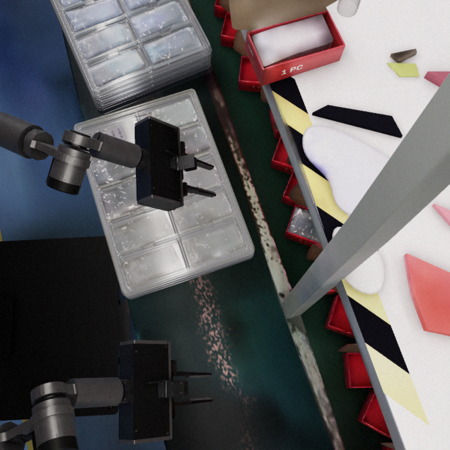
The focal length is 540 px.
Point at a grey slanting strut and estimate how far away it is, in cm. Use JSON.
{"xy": [426, 174], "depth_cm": 37.0}
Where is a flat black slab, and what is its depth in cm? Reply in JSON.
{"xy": [348, 118], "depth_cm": 83.6}
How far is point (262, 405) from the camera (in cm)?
111.9
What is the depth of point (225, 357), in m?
1.148
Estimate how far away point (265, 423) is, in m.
1.109
